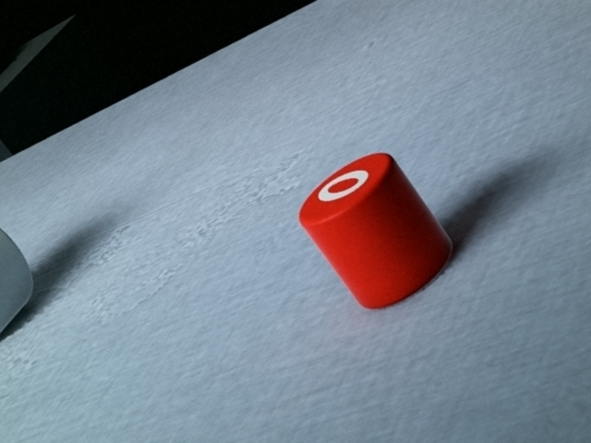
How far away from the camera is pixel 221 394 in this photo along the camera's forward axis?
16.18 inches

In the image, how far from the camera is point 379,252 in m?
0.384

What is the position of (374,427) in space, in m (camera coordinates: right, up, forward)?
(0.017, -0.045, 0.345)

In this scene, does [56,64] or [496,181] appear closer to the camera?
[496,181]

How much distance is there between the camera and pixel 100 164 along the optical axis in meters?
0.701

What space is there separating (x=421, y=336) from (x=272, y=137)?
0.217 metres

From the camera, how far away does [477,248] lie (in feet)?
1.277

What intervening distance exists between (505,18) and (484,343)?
0.667ft

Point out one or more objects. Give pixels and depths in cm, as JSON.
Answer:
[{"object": "red cylinder", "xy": [400, 232], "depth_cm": 38.4}]

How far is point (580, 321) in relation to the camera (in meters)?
0.329

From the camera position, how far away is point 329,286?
1.400 feet

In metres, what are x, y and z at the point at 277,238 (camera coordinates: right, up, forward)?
(-0.005, -0.005, 0.483)

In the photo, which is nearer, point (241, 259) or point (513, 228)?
point (513, 228)

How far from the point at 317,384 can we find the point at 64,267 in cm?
23.9

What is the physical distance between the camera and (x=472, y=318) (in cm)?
36.0

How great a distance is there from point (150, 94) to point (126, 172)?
10.4cm

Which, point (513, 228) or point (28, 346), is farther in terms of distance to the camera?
point (28, 346)

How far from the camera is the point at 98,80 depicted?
1130mm
